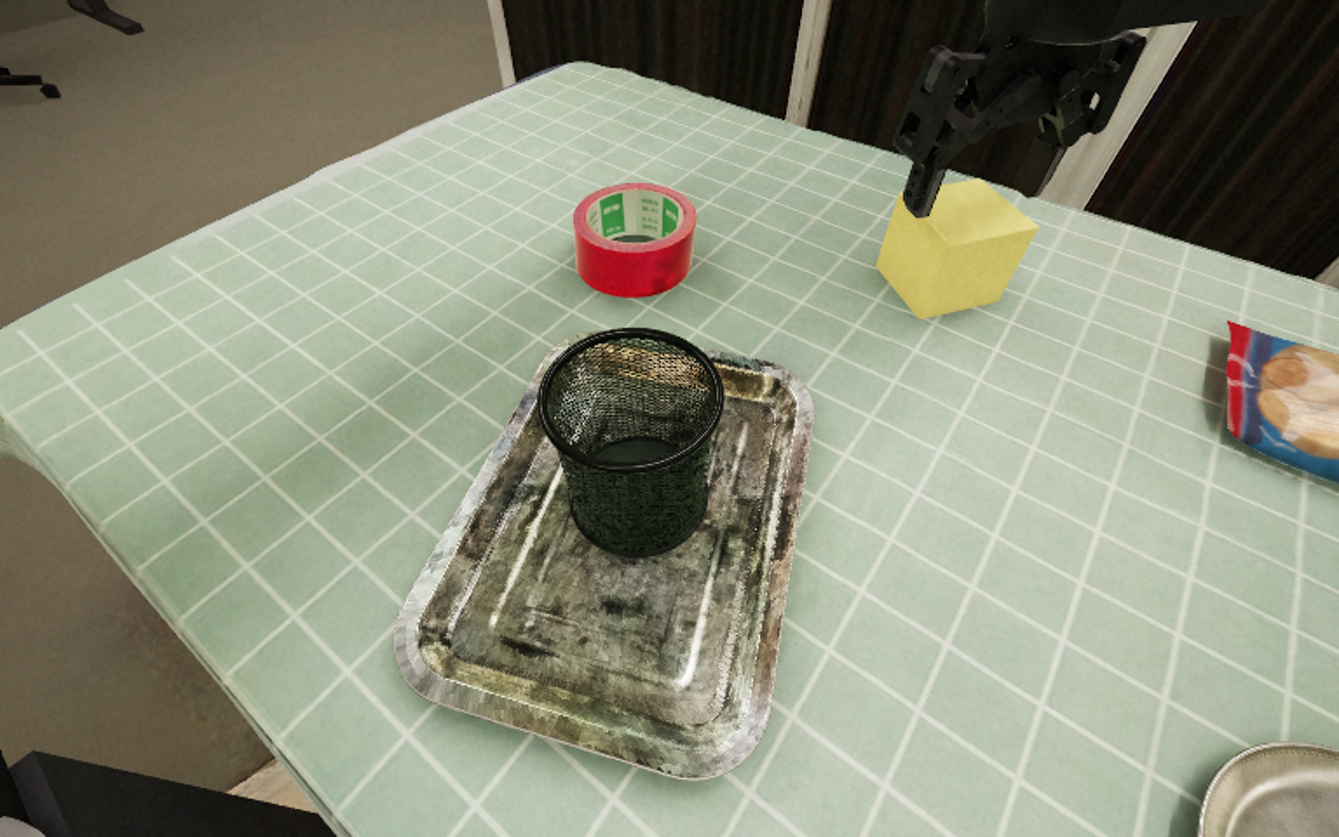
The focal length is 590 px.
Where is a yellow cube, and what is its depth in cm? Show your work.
Position in the image: (914, 251)
Endpoints: (912, 311), (985, 181)
Size in the image = √((985 - 912)² + (311 - 181)²) = 149 px
Physical size ≈ 11.2 cm
Depth = focal length × physical size / size in the image = 590 × 11.2 / 149 = 44.3 cm
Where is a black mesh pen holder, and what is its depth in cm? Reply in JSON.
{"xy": [632, 492], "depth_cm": 28.0}
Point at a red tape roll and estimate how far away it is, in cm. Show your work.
Position in the image: (670, 253)
Endpoints: (574, 240), (693, 240)
Size in the image = 693 - 574 = 119 px
Physical size ≈ 9.5 cm
Depth = focal length × physical size / size in the image = 590 × 9.5 / 119 = 47.1 cm
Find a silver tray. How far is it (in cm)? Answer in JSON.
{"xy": [544, 630], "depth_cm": 30.8}
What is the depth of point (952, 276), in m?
0.432
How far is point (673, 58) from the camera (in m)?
1.013
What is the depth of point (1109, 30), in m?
0.267
